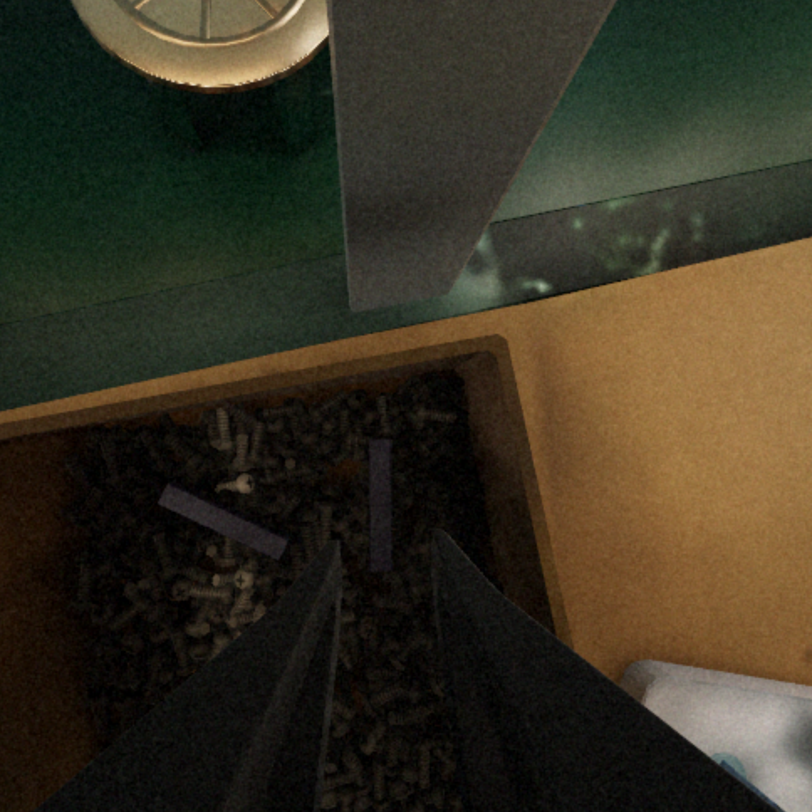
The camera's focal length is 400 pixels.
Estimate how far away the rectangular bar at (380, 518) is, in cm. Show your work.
Physical span: about 5.2 cm
Edges: (380, 437), (380, 571)
Span in the image = 571 - 437 = 134 px
Distance from the camera = focal length * physical span / span in the image = 400 * 5.2 / 134 = 15.5 cm
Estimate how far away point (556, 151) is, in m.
0.218
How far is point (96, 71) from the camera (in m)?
0.204
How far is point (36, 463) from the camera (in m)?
0.148
